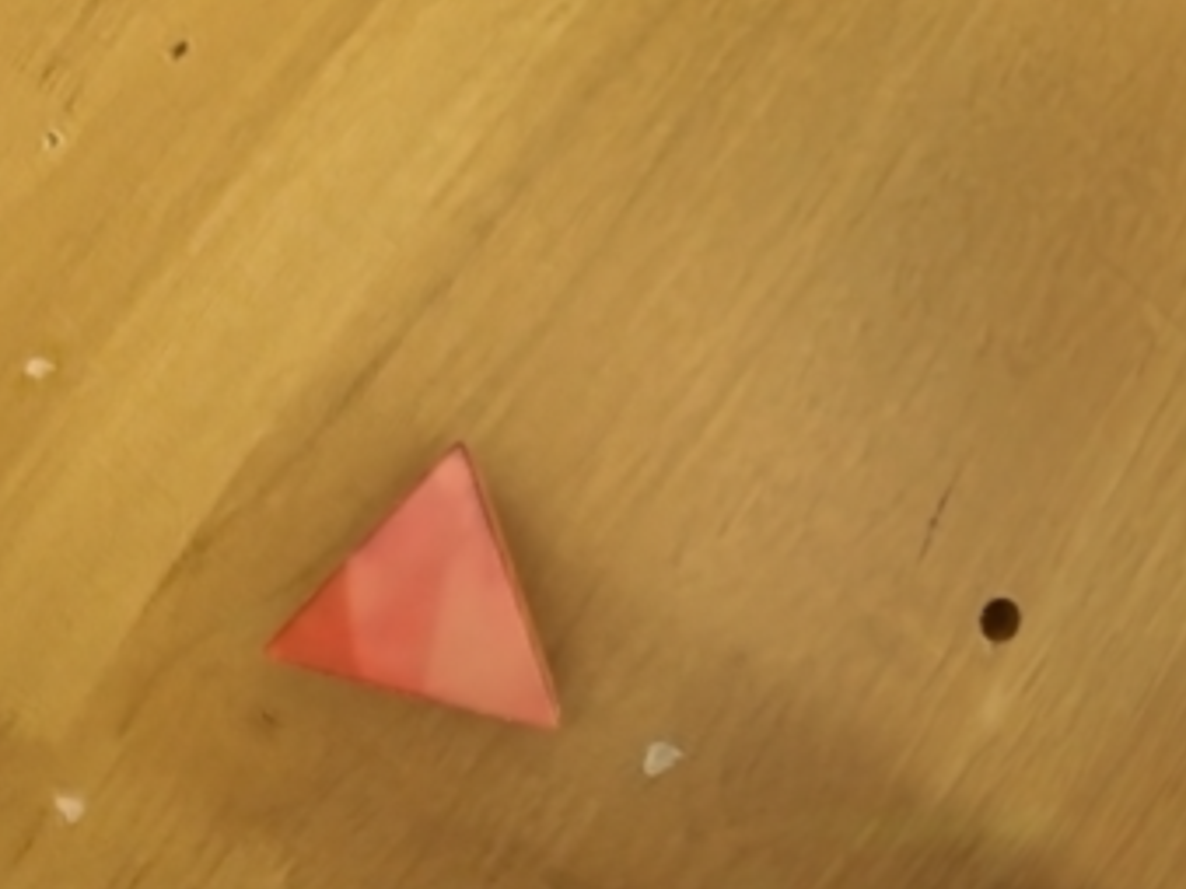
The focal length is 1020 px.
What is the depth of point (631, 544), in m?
0.194
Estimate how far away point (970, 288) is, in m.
0.199
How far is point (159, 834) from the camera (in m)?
0.188
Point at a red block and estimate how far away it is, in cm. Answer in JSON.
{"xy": [442, 596], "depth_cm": 15.3}
